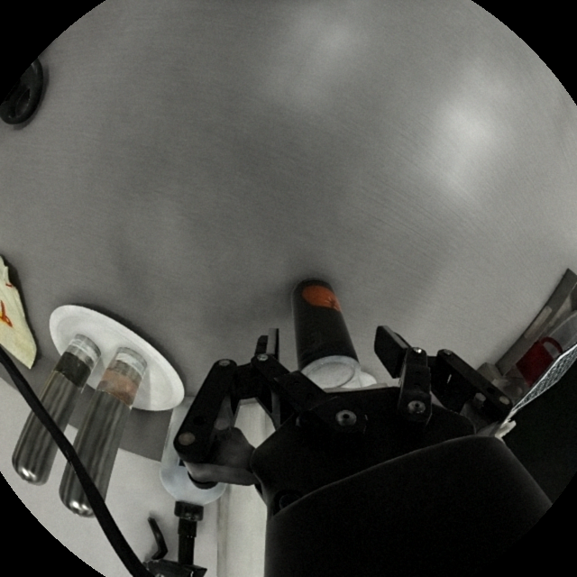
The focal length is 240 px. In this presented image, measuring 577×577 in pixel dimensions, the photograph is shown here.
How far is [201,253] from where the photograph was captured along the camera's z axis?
0.187m

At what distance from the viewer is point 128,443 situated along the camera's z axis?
26.4cm

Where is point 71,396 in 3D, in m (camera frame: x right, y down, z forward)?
(-0.262, 0.130, 0.176)

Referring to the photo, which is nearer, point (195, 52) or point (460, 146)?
point (195, 52)

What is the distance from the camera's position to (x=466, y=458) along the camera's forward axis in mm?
27

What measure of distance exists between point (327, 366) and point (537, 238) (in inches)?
13.43

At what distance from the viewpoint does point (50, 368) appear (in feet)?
0.879

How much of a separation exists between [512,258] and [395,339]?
24.2 cm

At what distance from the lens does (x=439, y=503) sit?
0.020 metres

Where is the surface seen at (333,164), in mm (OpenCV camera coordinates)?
(32, -90, 153)

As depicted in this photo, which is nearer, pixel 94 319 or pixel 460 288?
pixel 94 319

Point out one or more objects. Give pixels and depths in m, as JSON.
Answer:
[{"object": "mill", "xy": [129, 379], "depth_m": 0.220}, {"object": "small black container", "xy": [310, 301], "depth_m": 0.177}]

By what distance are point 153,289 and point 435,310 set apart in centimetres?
30.7

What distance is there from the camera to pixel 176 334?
238 millimetres

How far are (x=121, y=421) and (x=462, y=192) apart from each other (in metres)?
0.414

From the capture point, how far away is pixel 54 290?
0.641 ft

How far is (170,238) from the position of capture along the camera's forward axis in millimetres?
177

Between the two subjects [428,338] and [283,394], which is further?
[428,338]
